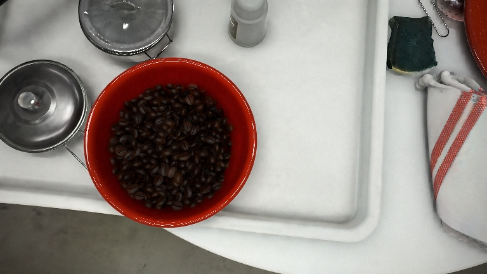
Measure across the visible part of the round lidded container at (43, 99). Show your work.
Real span ~ 9.5 cm
Endpoints: (43, 60), (43, 150)
Span in pixels = 150 - 60 = 90 px
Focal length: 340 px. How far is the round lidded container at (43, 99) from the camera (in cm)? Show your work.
Depth = focal length * real span / span in pixels = 340 * 9.5 / 90 = 35.9 cm
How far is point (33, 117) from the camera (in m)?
0.336
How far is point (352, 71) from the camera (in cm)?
39.8
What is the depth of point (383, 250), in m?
0.370
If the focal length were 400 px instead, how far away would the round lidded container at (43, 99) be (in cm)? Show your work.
Depth = focal length * real span / span in pixels = 400 * 9.5 / 90 = 42.2 cm
